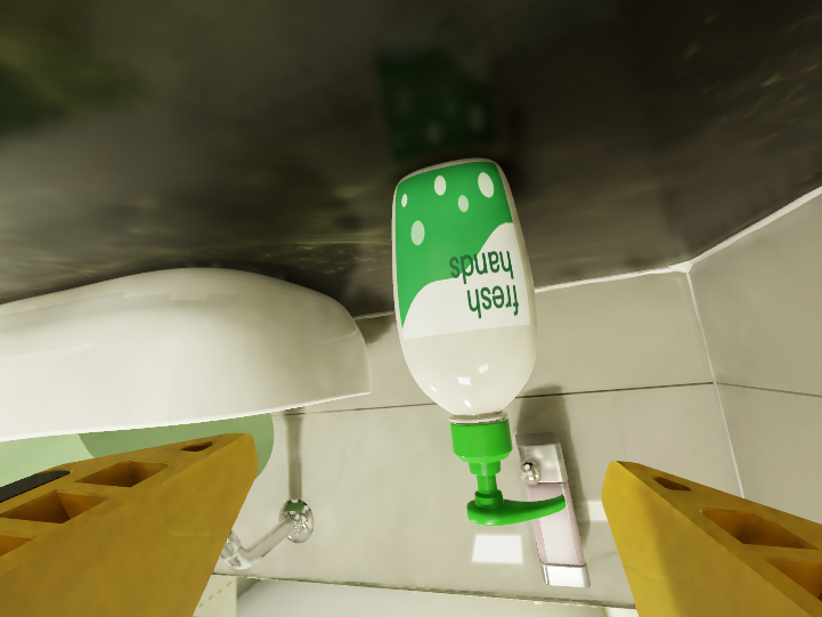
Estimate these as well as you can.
Input: Operator question: how far should I jog the arm left/right and up/down to center on pixel (91, 32)?
Output: Left 9.7 cm, up 10.9 cm.
Input: Does the TCP fall short of the white basin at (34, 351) after 20 cm along its heading? Yes or no?
Output: No.
Input: can u tell if the wall soap dispenser at (537, 447) is left or right of gripper
Output: Right.
Input: How far across, left or right, is the white soap bottle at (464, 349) from the jaws?
Output: Right 1.5 cm.
Input: Need the left-right offset of the green pump wrt the fingertips.
Output: Right 2.4 cm.
Input: Would the hand remain short of the green pump following a 10 cm forward move along its axis? Yes or no?
Output: No.
Input: Tell me whether the jaws would still fall short of the white soap bottle once pushed 3 cm along their axis. Yes or no?
Output: Yes.
